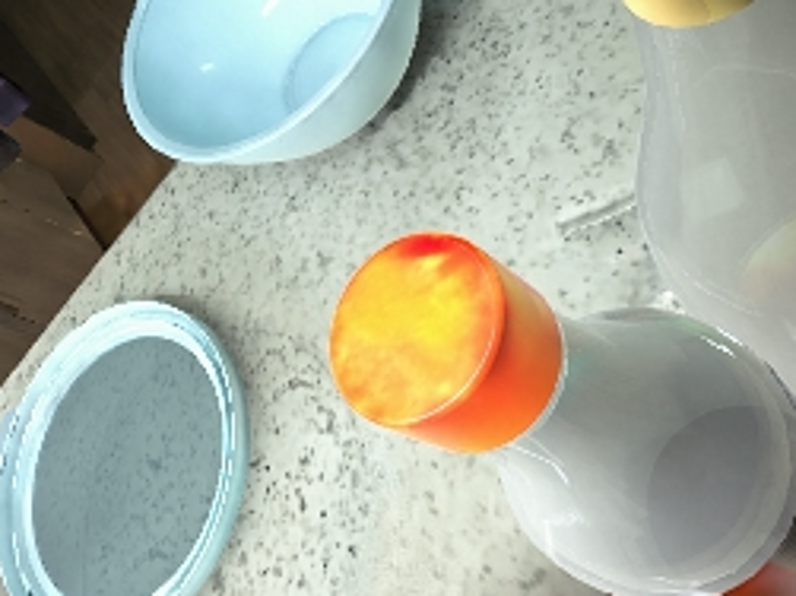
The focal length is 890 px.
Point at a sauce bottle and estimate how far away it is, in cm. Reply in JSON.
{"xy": [708, 496], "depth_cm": 17.6}
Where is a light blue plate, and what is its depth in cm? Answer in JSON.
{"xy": [87, 486], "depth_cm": 51.1}
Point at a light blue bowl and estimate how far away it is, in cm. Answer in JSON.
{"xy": [312, 7], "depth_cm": 52.9}
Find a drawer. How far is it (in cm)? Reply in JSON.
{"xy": [42, 194], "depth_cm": 185.1}
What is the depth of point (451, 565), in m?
0.376
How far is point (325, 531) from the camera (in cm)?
41.7
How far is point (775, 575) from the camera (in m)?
0.207
